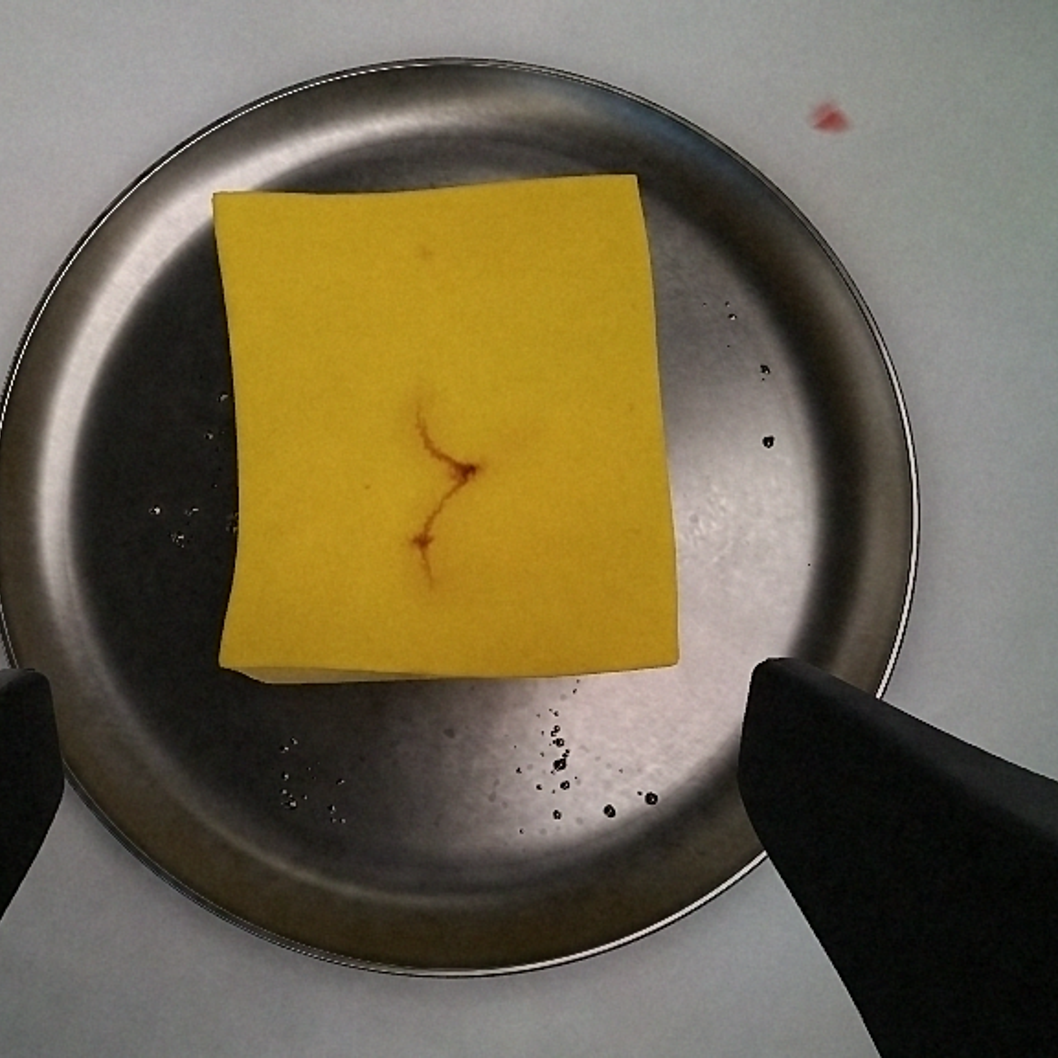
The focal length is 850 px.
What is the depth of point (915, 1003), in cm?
8.7
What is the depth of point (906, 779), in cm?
8.8
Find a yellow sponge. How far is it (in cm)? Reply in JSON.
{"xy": [456, 432], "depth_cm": 19.3}
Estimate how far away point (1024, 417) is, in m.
0.257
